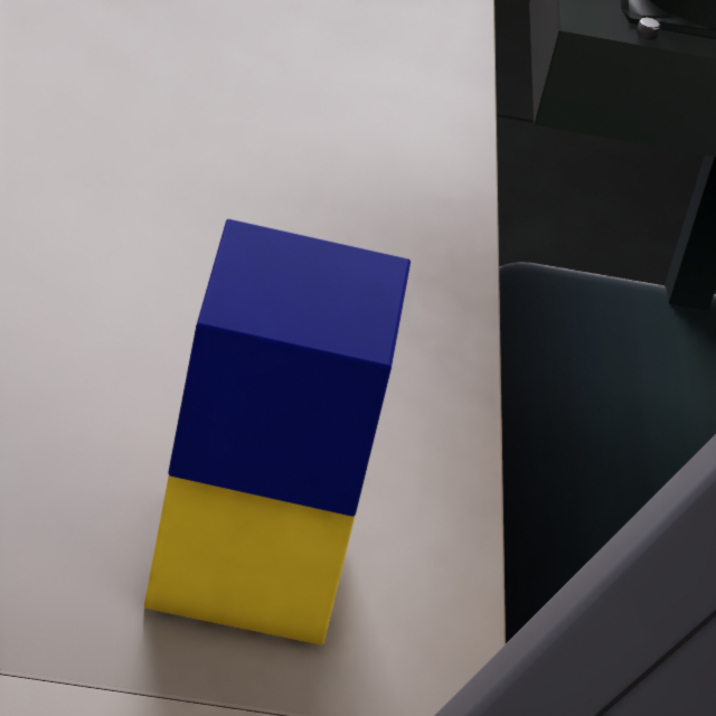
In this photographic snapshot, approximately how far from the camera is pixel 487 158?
1.175 metres

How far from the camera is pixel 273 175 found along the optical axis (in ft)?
3.721

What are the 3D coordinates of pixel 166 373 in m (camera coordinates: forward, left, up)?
(1.018, 0.069, -0.005)

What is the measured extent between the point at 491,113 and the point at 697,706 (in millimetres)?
911

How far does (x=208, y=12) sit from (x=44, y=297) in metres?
0.232

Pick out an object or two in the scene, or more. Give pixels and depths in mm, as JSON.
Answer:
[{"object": "blue cube", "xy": [329, 331], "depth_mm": 851}]

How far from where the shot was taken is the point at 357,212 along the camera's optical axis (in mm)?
1124

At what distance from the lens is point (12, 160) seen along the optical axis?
43.61 inches

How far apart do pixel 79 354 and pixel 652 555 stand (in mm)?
715

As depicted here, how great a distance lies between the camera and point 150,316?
104.3 cm

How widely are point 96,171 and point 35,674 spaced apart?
11.31 inches

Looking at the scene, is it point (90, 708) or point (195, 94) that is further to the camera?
point (195, 94)

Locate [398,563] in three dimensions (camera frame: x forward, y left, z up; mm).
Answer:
(958, -14, -70)

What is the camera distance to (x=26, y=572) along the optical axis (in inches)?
36.21

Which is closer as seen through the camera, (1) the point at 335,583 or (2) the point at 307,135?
(1) the point at 335,583

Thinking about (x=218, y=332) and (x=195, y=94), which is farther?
(x=195, y=94)

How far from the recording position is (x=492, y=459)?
101.3cm

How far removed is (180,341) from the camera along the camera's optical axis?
3.394 feet
